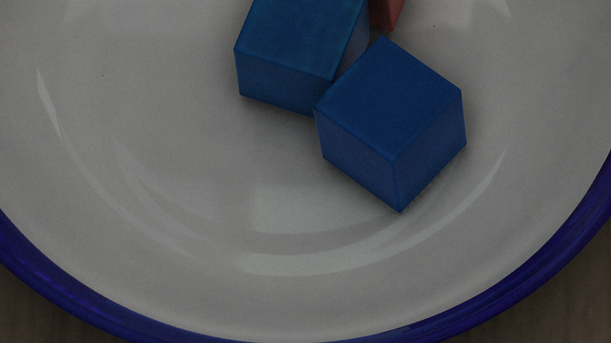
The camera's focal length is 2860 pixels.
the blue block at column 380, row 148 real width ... 1.1 inches
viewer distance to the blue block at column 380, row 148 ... 20.2 inches
